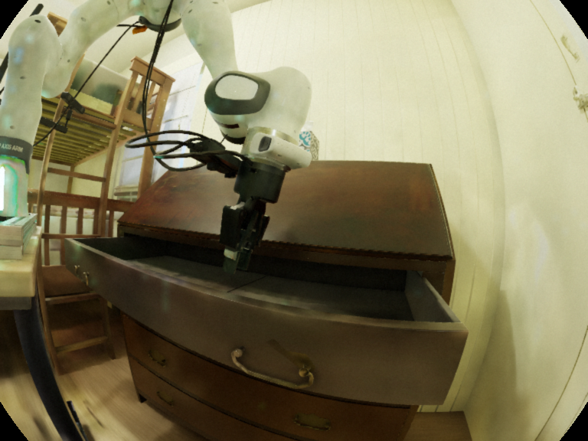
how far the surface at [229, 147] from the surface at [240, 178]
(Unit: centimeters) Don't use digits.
ninety-three centimetres
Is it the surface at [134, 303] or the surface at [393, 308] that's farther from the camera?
the surface at [393, 308]
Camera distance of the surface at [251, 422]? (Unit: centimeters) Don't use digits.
fifty centimetres
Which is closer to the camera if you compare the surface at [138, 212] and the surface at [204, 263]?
the surface at [138, 212]
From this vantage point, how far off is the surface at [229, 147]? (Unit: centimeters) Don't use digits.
one hundred eighteen centimetres
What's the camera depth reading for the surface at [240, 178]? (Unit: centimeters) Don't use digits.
thirty-five centimetres
